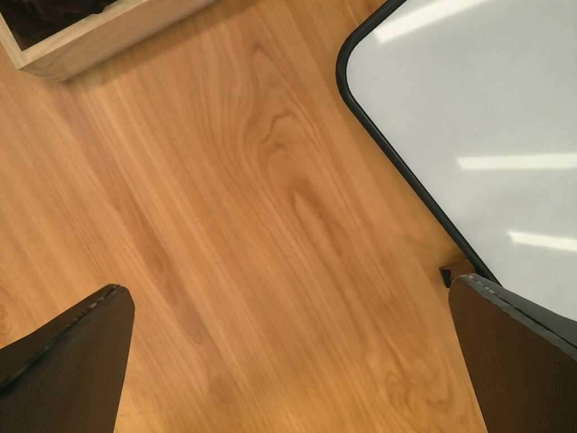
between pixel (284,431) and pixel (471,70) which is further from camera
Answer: Pixel (284,431).
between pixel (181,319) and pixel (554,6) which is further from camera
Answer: Pixel (181,319).
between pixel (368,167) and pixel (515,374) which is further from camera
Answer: Pixel (368,167).
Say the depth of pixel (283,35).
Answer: Roughly 30.9 cm.
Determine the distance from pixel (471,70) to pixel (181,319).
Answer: Roughly 21.1 cm.
